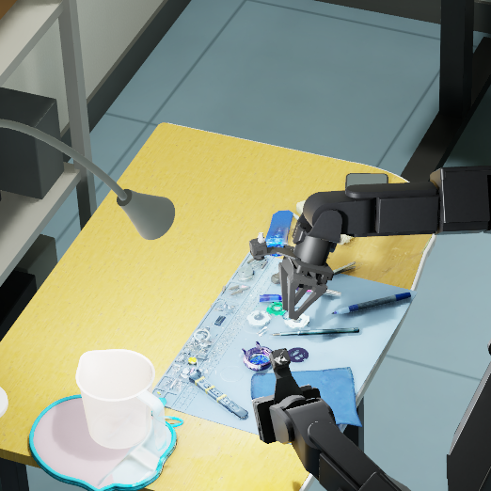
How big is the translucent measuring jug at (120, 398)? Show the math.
Real size ≈ 16.1 cm
Edges: (109, 350), (132, 446)
Size in the image = √((132 − 109)² + (446 − 350)²) = 99 px
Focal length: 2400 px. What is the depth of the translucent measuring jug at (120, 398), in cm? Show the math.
Depth = focal length × real size ÷ size in the image = 2400 × 16.1 ÷ 99 = 390.3 cm
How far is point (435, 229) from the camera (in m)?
3.931
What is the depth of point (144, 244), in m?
4.293
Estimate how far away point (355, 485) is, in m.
3.443
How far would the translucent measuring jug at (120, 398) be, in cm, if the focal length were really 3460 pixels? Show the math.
Depth = focal length × real size ÷ size in the image = 3460 × 16.1 ÷ 99 = 562.7 cm
